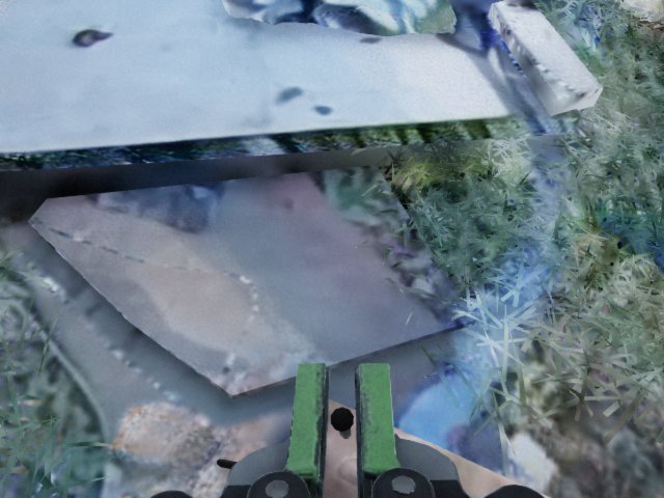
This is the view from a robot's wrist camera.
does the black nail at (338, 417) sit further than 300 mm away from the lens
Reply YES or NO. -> NO
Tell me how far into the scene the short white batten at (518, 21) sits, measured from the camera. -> The camera is 326 mm from the short white batten at (518, 21).
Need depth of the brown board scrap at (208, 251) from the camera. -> Its depth is about 298 mm.
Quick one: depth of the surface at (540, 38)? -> 316 mm.
